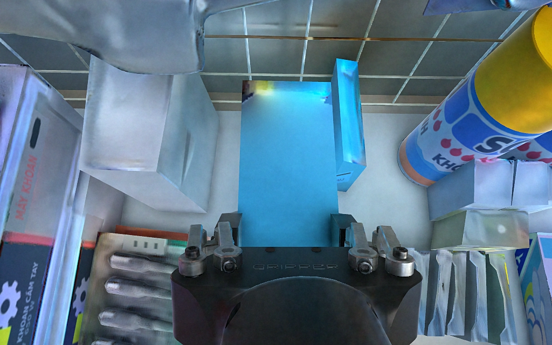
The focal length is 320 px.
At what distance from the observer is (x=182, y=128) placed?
25.8 centimetres

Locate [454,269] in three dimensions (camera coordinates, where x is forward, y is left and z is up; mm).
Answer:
(277, -152, -83)

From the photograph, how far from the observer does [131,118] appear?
0.223 m

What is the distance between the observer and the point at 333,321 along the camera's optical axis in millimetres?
73

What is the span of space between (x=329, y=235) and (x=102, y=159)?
0.510 feet

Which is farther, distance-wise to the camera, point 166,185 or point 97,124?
point 166,185

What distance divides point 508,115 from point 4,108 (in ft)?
1.056

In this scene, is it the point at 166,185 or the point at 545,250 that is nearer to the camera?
the point at 166,185

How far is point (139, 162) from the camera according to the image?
0.215 meters

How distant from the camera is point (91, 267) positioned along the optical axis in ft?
0.934

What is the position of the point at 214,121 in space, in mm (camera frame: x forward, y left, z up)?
(354, 67, 56)

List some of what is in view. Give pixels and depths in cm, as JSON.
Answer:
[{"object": "spray can", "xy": [464, 132], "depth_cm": 25.0}, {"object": "white carton", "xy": [151, 153], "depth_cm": 21.7}, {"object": "translucent case", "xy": [469, 223], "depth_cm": 27.7}, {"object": "light blue box", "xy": [280, 114], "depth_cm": 22.4}]

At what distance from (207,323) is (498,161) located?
27.3 cm

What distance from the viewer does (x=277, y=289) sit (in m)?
0.088

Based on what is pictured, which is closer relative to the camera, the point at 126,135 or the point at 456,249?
the point at 126,135

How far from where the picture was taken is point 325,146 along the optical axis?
21.8 cm

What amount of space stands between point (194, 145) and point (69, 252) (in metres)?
0.131

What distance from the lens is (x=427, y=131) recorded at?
0.296m
